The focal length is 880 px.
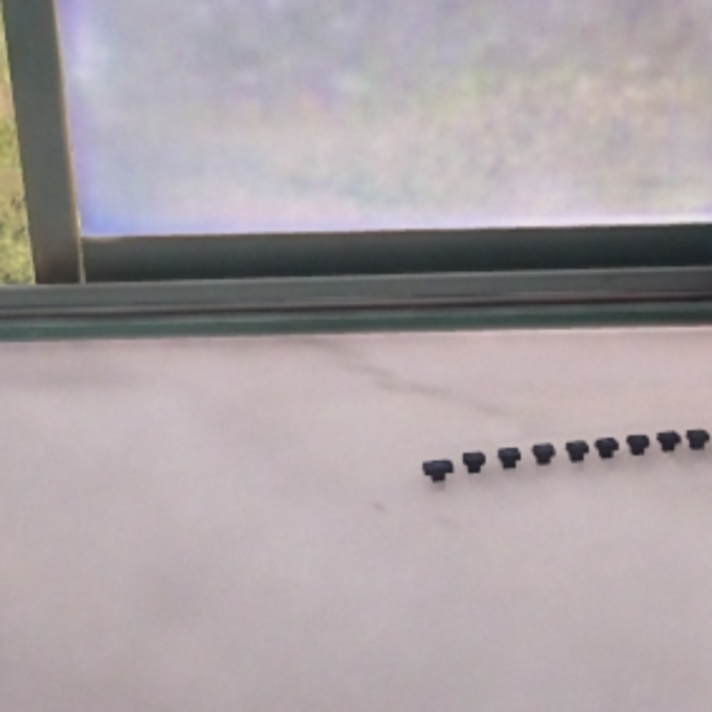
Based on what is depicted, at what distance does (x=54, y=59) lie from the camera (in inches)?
30.19

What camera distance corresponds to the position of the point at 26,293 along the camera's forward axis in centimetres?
83.6

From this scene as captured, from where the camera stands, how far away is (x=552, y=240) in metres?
0.858

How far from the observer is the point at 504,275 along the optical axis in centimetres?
84.4

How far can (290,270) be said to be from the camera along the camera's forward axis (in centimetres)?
86.2

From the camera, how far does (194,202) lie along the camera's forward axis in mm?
835

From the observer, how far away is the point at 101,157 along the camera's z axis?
812mm

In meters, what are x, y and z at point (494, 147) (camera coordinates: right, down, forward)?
(0.134, -0.204, 0.822)

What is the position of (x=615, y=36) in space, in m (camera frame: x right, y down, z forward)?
(0.242, -0.300, 0.779)

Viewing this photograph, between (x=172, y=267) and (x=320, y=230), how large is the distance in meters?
0.150

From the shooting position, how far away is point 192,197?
833 millimetres

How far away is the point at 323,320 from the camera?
31.86 inches

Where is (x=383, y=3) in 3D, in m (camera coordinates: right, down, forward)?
(0.025, -0.323, 0.759)
